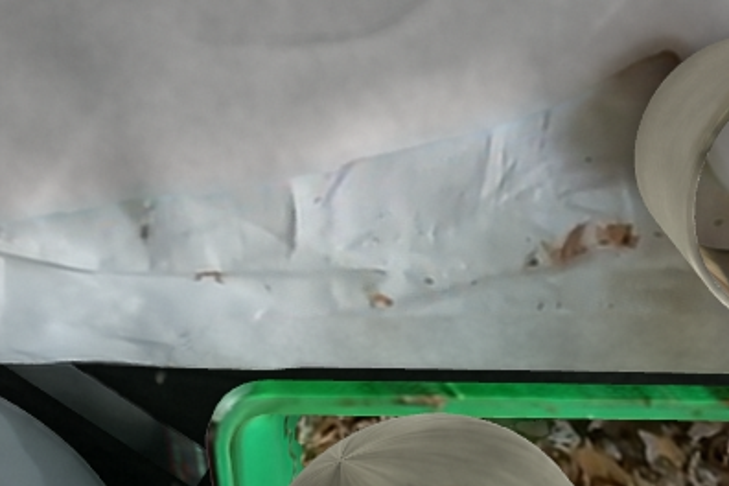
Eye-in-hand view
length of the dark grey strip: 97mm
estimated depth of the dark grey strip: 393mm
